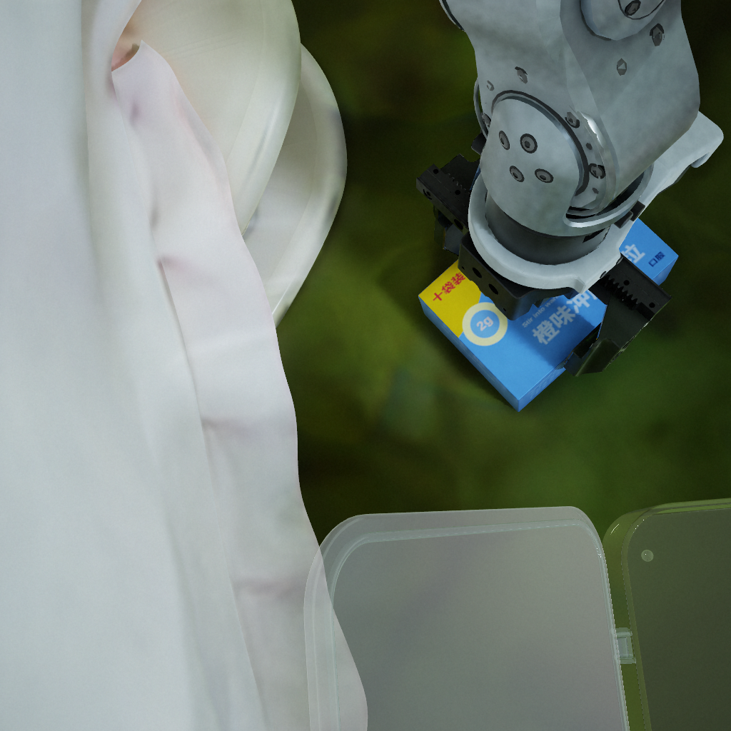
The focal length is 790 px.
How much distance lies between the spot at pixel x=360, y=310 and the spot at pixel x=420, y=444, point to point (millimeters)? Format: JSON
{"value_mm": 86}

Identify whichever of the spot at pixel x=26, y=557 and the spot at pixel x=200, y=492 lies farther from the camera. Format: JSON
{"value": "spot at pixel x=200, y=492"}

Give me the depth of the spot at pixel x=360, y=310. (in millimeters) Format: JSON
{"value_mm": 463}

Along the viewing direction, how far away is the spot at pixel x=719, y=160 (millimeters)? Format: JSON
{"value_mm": 443}

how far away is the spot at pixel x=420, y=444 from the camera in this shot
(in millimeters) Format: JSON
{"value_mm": 441}

